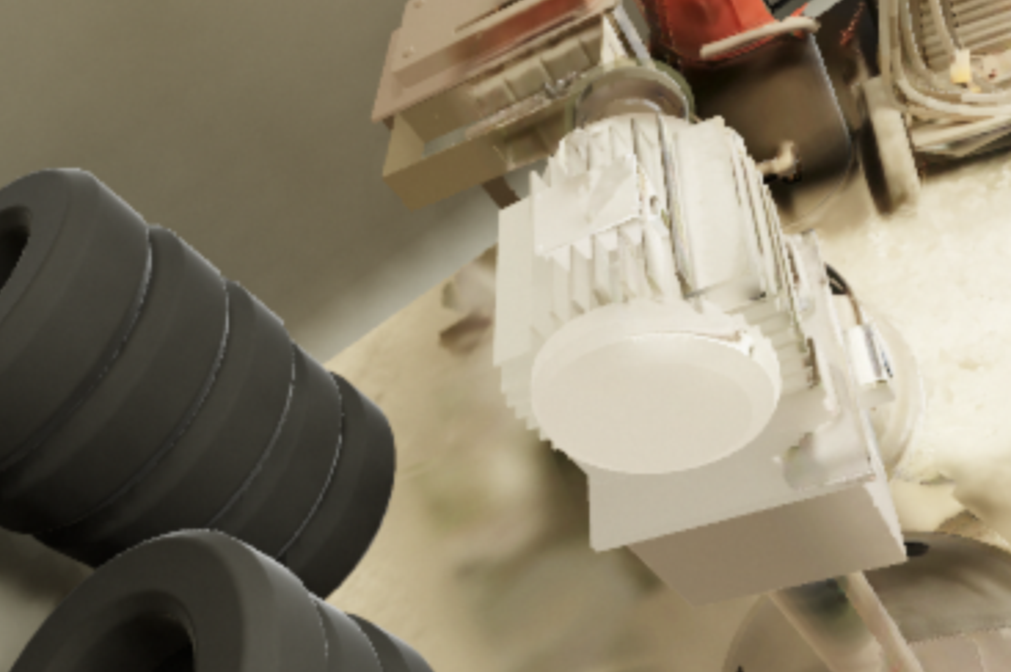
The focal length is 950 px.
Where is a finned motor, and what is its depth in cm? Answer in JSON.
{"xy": [632, 276], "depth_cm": 55.6}
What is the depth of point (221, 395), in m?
2.04
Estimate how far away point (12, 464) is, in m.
1.85
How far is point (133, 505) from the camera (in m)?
1.99
